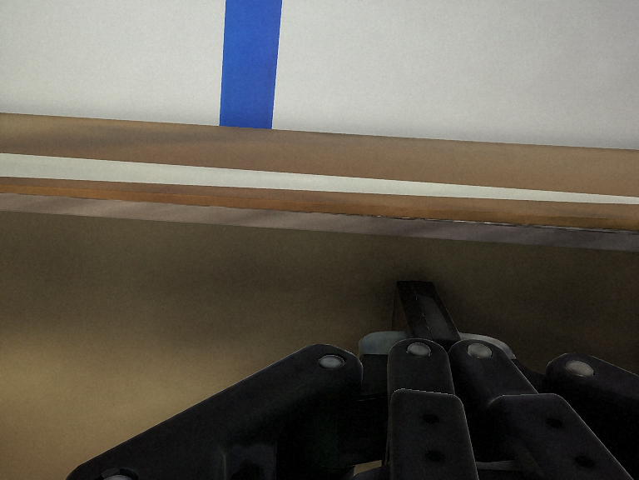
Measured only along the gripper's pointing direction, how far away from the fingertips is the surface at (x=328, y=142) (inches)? 3.7
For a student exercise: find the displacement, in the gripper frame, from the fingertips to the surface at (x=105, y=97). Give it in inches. left by 4.8, then up by 1.9, then forward by 4.8
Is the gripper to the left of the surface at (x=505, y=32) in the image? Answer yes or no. yes
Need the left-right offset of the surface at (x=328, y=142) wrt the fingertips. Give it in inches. left by 0.9
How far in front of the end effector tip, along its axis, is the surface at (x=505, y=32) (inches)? 4.8
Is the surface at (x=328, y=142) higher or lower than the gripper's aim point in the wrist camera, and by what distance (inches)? up by 1.3
